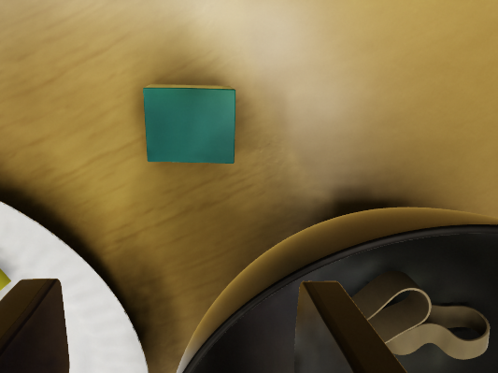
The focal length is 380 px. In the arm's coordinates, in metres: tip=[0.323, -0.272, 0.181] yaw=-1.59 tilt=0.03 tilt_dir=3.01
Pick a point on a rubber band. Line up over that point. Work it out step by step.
Rubber band: pixel (441, 337)
Going straight down, the gripper lands at: (191, 190)
Error right in the picture ≈ 0.107 m
Error up in the picture ≈ -0.060 m
Picture right, in the arm's axes = (cos(yaw), sin(yaw)) = (cos(-1.59), sin(-1.59)) = (-0.019, -1.000)
Picture up, in the arm's axes = (-sin(yaw), cos(yaw)) = (1.000, -0.019)
Move = error right · picture right + error up · picture up = 0.107 · (-0.019, -1.000) + (-0.060) · (1.000, -0.019) = (-0.062, -0.106) m
Goal = tip + move = (0.323, -0.272) + (-0.062, -0.106) = (0.261, -0.378) m
Length of the move = √((-0.062)² + (-0.106)²) = 0.123 m
Lined up before moving (within 0.02 m)? 0.123 ≥ 0.02, so no
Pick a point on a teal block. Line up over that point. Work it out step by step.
Teal block: pixel (209, 122)
Going straight down, the gripper lands at: (191, 190)
Error right in the picture ≈ 0.007 m
Error up in the picture ≈ 0.031 m
Picture right, in the arm's axes = (cos(yaw), sin(yaw)) = (cos(-1.59), sin(-1.59)) = (-0.019, -1.000)
Picture up, in the arm's axes = (-sin(yaw), cos(yaw)) = (1.000, -0.019)
Move = error right · picture right + error up · picture up = 0.007 · (-0.019, -1.000) + 0.031 · (1.000, -0.019) = (0.031, -0.008) m
Goal = tip + move = (0.323, -0.272) + (0.031, -0.008) = (0.354, -0.280) m
Length of the move = √(0.031² + (-0.008)²) = 0.032 m
Lined up before moving (within 0.02 m)? 0.032 ≥ 0.02, so no
